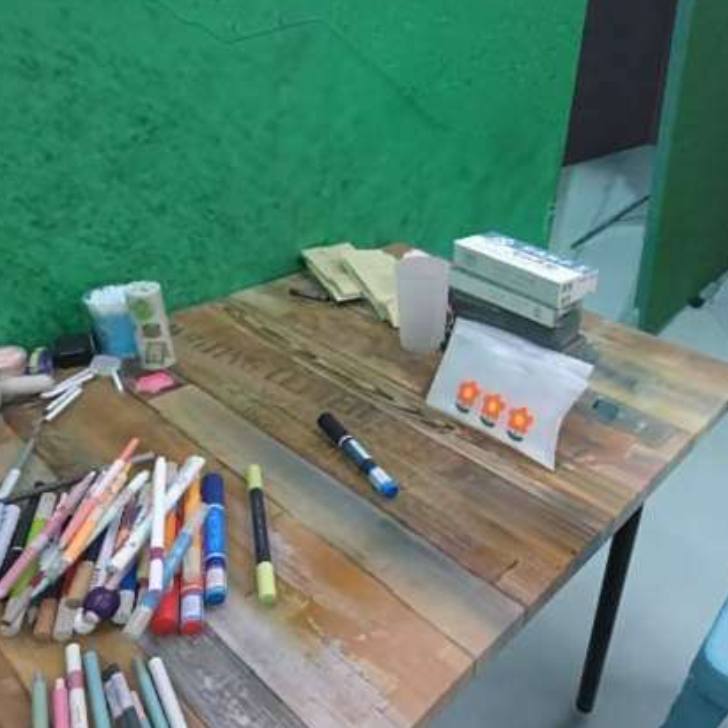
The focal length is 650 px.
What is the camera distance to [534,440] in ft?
2.166

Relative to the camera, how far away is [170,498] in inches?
22.85

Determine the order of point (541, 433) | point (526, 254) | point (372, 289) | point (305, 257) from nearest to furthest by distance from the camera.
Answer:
point (541, 433)
point (526, 254)
point (372, 289)
point (305, 257)

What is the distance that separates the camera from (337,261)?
3.570ft

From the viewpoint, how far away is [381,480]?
629 millimetres

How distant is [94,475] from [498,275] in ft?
1.466

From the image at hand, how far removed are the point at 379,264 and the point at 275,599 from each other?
640 millimetres

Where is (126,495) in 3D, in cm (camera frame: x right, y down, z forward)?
(-20.0, 11.3, 60.4)

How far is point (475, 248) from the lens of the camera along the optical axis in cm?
71.7

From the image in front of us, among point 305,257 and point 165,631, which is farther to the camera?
point 305,257

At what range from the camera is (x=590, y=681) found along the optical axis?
44.07 inches

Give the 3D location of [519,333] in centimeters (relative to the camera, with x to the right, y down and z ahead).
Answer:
(17.6, -3.5, 71.0)

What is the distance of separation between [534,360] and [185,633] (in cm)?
41.3

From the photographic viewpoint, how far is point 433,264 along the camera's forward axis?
0.882 meters

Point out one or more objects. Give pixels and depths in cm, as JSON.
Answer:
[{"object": "black marker", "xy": [371, 468], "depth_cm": 64.6}]

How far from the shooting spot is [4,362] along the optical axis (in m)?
0.843

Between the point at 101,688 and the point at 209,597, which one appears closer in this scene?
the point at 101,688

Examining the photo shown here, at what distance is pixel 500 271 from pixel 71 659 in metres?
0.510
